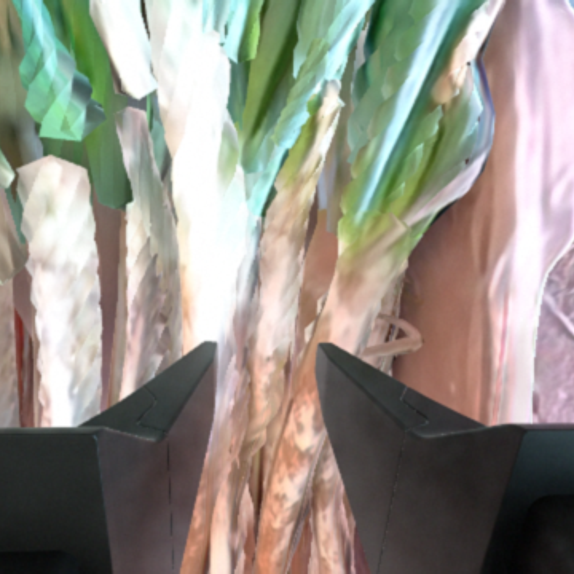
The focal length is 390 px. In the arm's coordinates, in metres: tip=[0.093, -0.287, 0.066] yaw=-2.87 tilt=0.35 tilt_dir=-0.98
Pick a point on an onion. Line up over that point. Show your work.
Onion: at (278, 182)
Where the gripper would land: (271, 337)
Error right in the image ≈ 0.001 m
Error up in the image ≈ 0.061 m
Image right, in the arm's axes = (cos(yaw), sin(yaw)) = (cos(-2.87), sin(-2.87)) = (-0.963, -0.268)
Image up, in the arm's axes = (-sin(yaw), cos(yaw)) = (0.268, -0.963)
Move = error right · image right + error up · image up = 0.001 · (-0.963, -0.268) + 0.061 · (0.268, -0.963) = (0.015, -0.059) m
New position = tip + move = (0.093, -0.287) + (0.015, -0.059) = (0.108, -0.346) m
Distance to move = √(0.015² + (-0.059)²) = 0.061 m
Lined up before the move (within 0.02 m)? 0.061 ≥ 0.02, so no
